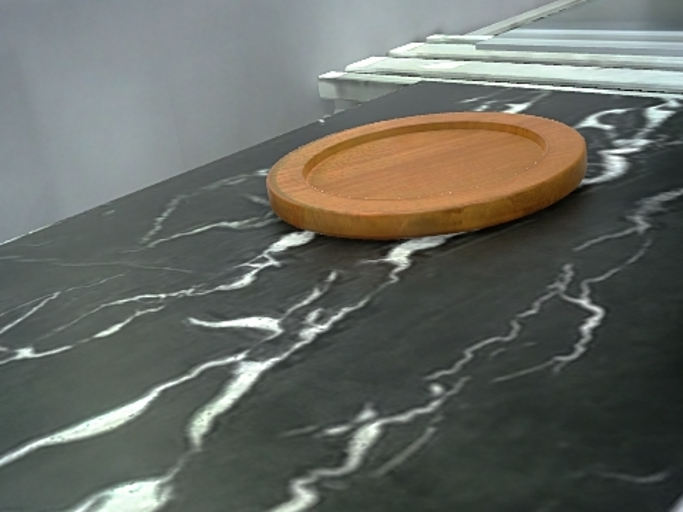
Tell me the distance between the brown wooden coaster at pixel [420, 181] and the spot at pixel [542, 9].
The direct distance between the brown wooden coaster at pixel [420, 181] and the spot at pixel [542, 9] works out to 32.6 cm.

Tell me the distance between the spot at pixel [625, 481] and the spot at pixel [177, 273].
The direct distance between the spot at pixel [625, 481] and the spot at pixel [177, 273] works out to 13.1 cm.

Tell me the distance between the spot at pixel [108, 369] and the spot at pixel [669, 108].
The direct distance between the spot at pixel [108, 369] and the spot at pixel [669, 108] works out to 20.5 cm.

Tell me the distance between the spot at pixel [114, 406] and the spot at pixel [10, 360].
The direct distance between the spot at pixel [114, 406] and the spot at pixel [10, 360] works out to 3.8 cm.

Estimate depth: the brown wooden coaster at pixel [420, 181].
From where the picture was taken, the brown wooden coaster at pixel [420, 181] is about 26.4 cm away.

